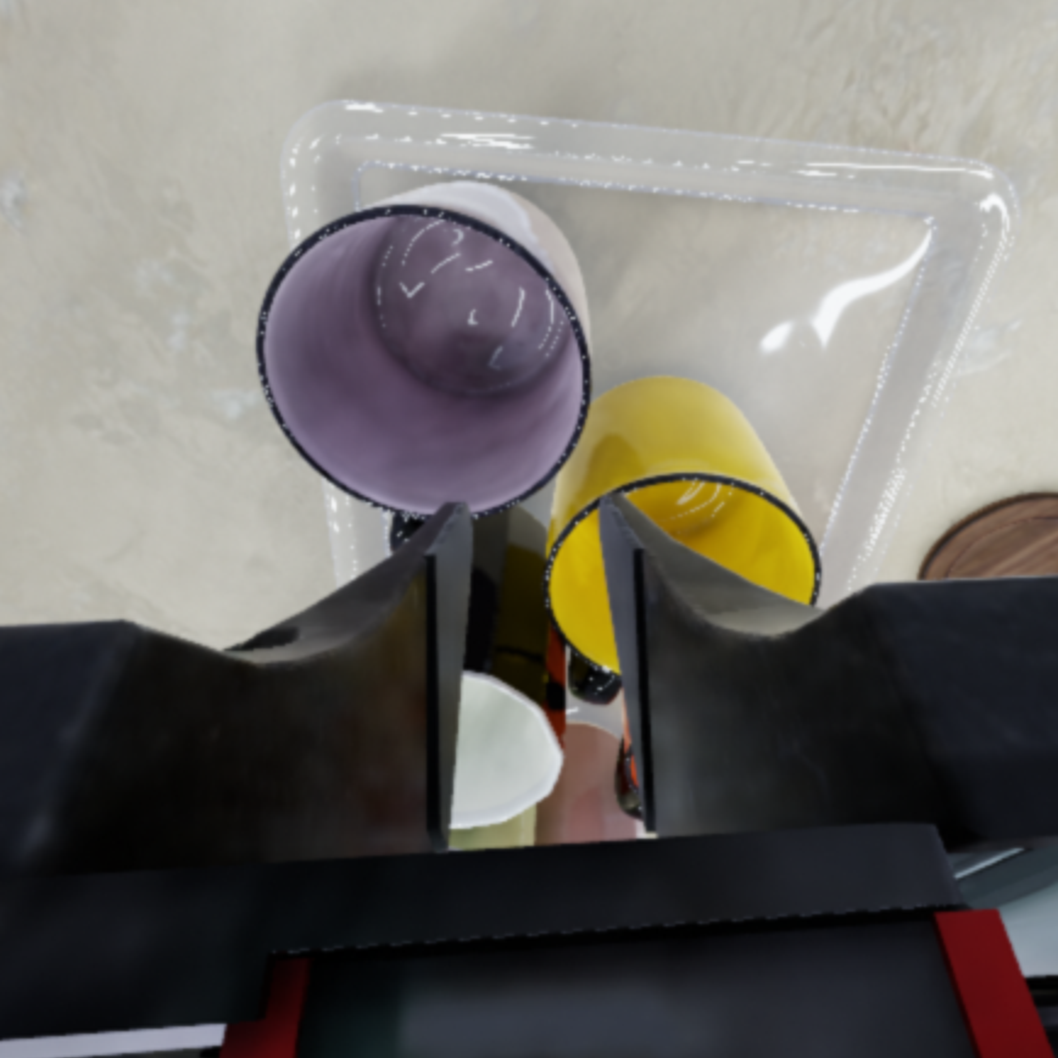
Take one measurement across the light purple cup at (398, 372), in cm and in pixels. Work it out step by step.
Real size: about 9.2 cm
Endpoints: (275, 421), (585, 299)
Size in the image = sqrt((585 - 275)^2 + (421 - 299)^2) = 333 px
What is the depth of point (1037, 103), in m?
0.208
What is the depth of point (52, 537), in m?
0.314
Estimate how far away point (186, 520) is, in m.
0.306
